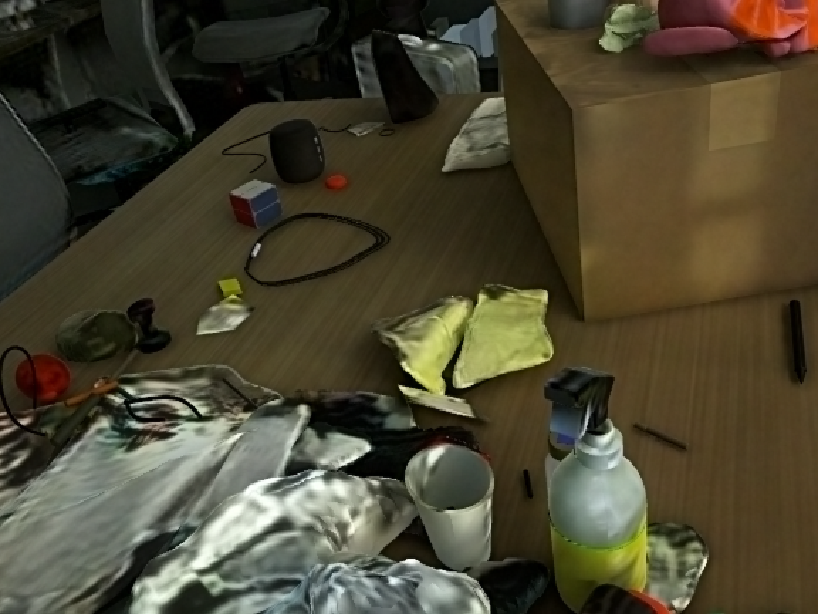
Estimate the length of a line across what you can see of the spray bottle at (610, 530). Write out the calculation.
Actual size ≈ 6.6 cm
Edge pixels: (551, 530), (646, 530)
Size in the image = 646 − 551 = 95 px
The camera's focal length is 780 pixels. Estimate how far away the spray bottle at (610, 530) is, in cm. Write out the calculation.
Distance from the camera = focal length × actual size ÷ size in the image = 780 × 6.6 ÷ 95 = 54.2 cm
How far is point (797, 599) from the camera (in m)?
0.580
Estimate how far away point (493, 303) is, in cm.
89.1
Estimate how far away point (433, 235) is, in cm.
113.0
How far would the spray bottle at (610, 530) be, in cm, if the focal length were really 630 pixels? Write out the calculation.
Distance from the camera = focal length × actual size ÷ size in the image = 630 × 6.6 ÷ 95 = 43.8 cm
